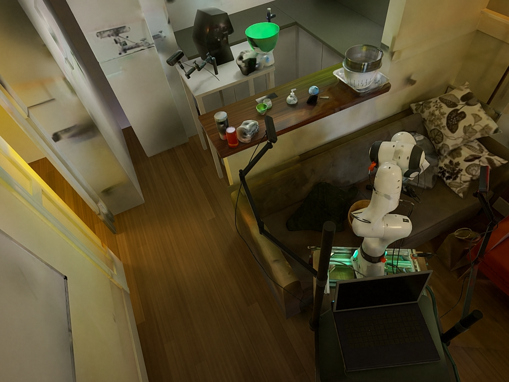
What does the laptop computer measure across?
A: 4 centimetres
B: 17 centimetres
C: 37 centimetres
D: 8 centimetres
C
